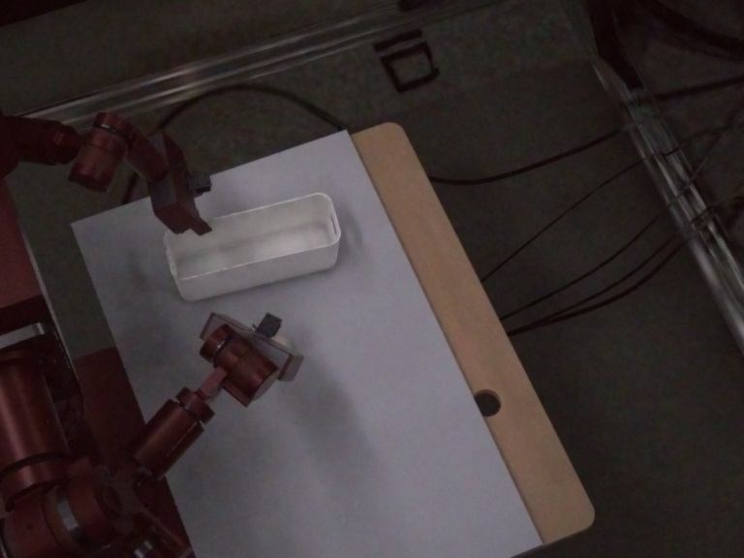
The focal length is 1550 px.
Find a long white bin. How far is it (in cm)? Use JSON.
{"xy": [204, 271], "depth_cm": 256.6}
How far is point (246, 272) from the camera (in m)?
2.499
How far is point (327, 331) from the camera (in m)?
2.523
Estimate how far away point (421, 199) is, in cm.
265.9
